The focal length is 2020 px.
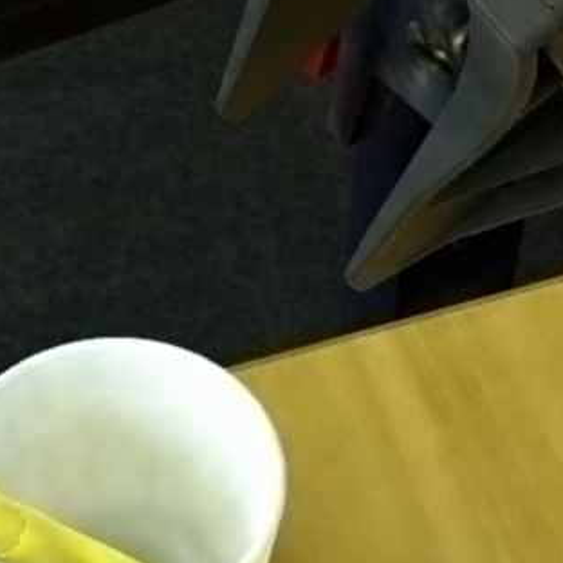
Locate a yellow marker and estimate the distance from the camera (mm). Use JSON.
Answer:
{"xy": [56, 544], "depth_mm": 559}

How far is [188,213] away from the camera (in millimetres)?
1707

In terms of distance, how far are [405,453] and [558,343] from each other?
0.239ft

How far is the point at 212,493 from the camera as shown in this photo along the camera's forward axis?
614mm

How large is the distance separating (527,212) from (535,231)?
119.1cm

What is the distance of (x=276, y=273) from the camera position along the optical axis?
1.67 m

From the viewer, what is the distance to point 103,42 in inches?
72.15

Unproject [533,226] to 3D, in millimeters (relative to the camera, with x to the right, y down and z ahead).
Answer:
(213, -47, 1713)

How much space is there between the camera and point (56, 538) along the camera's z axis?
1.834ft

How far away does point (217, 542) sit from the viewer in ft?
2.05

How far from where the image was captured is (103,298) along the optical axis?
1.65 meters

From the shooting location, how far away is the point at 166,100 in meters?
1.79

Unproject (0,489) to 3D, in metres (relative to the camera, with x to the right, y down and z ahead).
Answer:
(-0.083, 0.061, 0.597)
